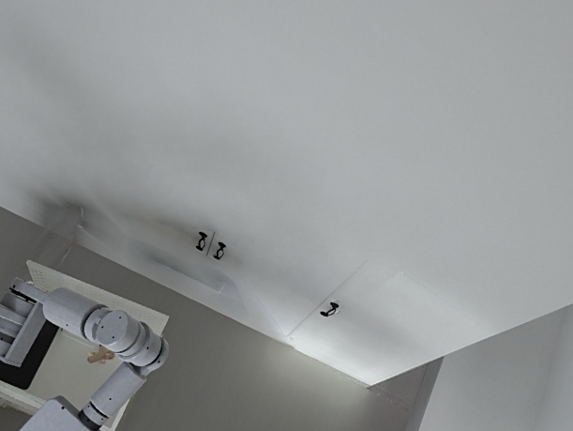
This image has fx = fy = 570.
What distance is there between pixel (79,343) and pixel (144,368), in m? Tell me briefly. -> About 0.77 meters.
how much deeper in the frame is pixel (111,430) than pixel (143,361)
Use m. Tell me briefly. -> 0.43 meters more distance.
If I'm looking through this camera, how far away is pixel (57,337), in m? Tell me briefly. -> 1.67 meters, roughly.
